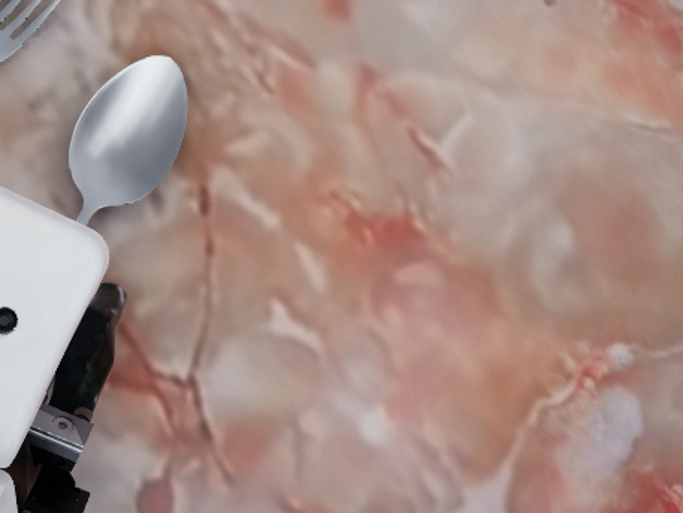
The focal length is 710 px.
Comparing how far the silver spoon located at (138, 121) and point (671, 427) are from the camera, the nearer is the silver spoon located at (138, 121).
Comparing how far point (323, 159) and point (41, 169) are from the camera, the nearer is point (41, 169).
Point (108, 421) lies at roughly 278 mm from the camera.
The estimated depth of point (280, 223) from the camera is 319 mm.
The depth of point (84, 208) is 281 mm.
